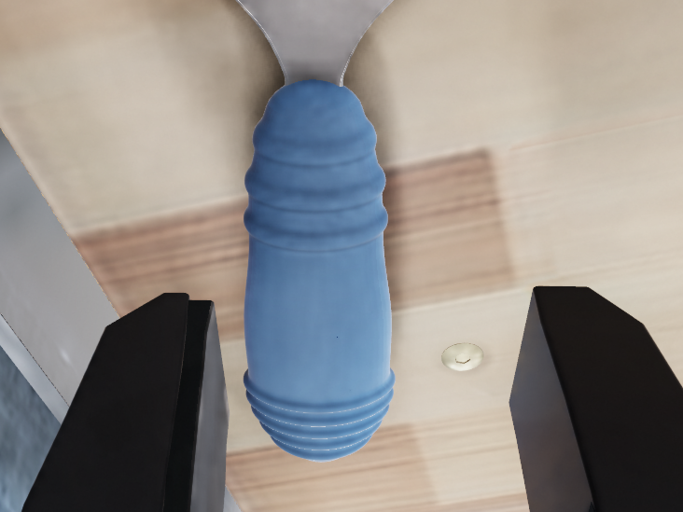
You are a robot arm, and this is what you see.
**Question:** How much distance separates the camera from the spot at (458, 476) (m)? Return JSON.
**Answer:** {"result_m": 0.192}

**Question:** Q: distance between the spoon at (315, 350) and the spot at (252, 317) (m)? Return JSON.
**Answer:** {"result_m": 0.010}

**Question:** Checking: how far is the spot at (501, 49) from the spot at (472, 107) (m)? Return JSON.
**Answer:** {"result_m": 0.009}

